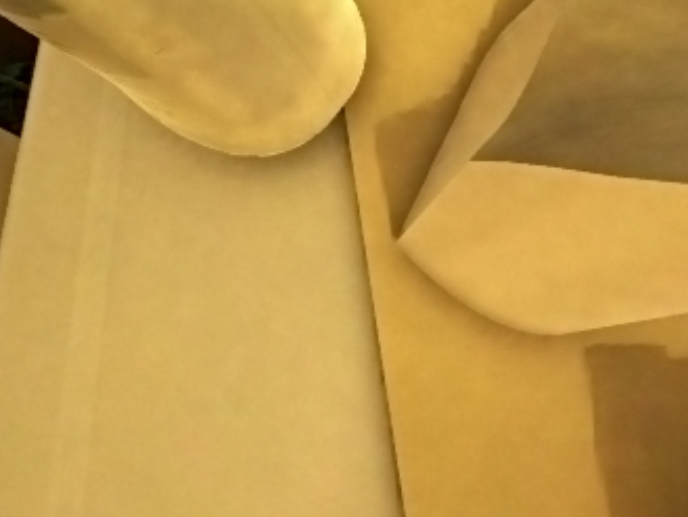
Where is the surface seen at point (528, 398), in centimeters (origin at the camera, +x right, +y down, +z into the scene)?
(4.7, 3.2, 15.3)

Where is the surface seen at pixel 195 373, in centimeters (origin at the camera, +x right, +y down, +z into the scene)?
(-4.5, 3.2, 18.6)

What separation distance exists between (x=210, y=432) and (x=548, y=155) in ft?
0.463

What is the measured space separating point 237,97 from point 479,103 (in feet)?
0.218

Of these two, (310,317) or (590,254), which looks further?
(310,317)

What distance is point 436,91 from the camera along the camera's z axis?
0.571 feet

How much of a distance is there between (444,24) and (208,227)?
0.106 m

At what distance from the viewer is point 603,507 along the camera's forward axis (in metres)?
0.146

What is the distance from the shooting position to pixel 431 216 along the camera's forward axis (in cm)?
12.6

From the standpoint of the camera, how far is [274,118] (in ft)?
0.513

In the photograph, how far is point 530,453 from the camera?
0.497 ft

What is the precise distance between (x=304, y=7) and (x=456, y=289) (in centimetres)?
8.3

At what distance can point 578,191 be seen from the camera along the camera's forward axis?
67 millimetres

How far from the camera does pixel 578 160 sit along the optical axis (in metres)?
0.067

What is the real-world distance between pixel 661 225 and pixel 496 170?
2.8 centimetres

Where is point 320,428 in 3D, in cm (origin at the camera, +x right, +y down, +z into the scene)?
(-0.6, 4.4, 17.2)

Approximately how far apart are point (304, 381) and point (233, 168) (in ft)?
0.244

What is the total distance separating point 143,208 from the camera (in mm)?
203

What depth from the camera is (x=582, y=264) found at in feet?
0.274
